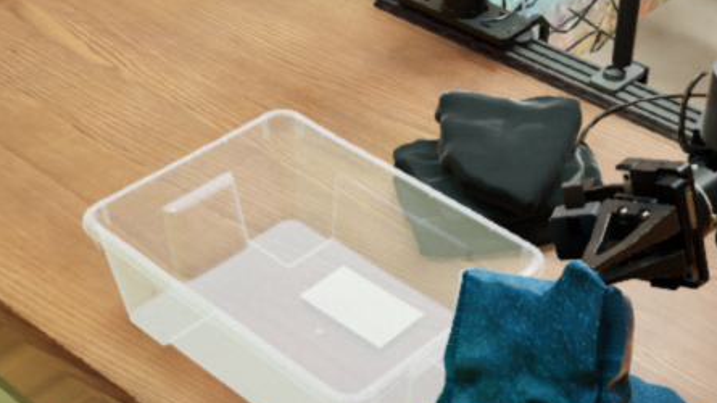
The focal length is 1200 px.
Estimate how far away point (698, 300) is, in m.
1.309
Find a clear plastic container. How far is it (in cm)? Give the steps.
Pixel: (292, 253)
Opposite edges: (214, 375), (376, 158)
Size in the image = sqrt((376 - 214)**2 + (375 - 158)**2) = 271 px
Physical size ~ 28.4 cm
Depth = focal length * physical size / size in the image = 1200 * 28.4 / 271 = 125.8 cm
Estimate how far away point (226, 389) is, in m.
1.198
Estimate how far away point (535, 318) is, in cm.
92.9
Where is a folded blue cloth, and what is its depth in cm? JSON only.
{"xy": [574, 345], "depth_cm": 89.7}
